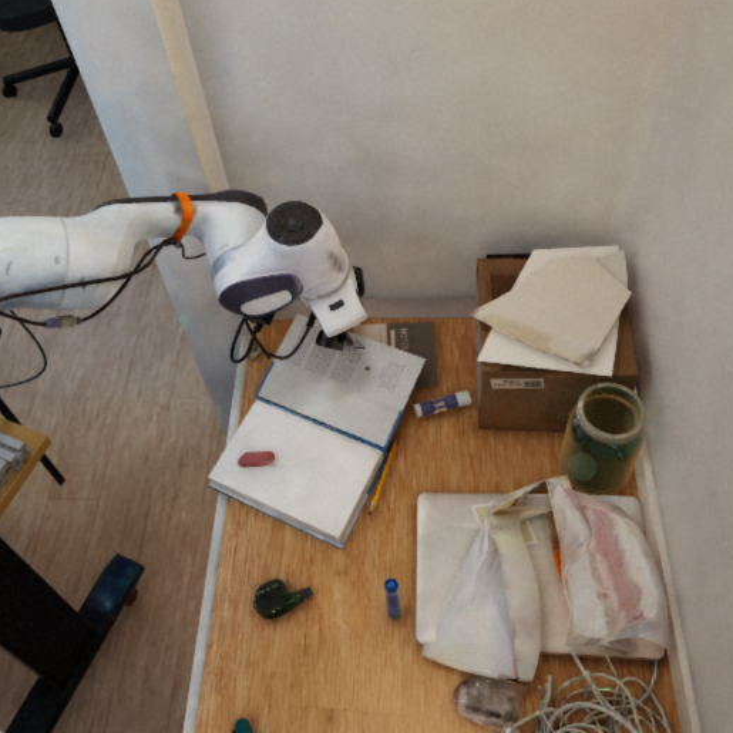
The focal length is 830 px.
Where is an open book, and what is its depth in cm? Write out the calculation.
Pixel: (335, 386)
Edge pixels: (273, 517), (363, 337)
Apparent size = √((363 - 273)² + (517 - 337)²) = 201 px
Physical size ≈ 32.0 cm
Distance = focal length · physical size / apparent size = 830 · 32.0 / 201 = 132.1 cm
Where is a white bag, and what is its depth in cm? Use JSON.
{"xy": [592, 530], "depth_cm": 111.1}
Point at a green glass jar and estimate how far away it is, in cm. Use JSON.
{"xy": [584, 463], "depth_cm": 115.1}
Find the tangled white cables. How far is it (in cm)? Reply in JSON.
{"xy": [608, 709], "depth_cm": 99.5}
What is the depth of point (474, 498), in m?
1.218
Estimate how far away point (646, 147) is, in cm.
115.1
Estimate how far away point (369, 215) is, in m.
1.326
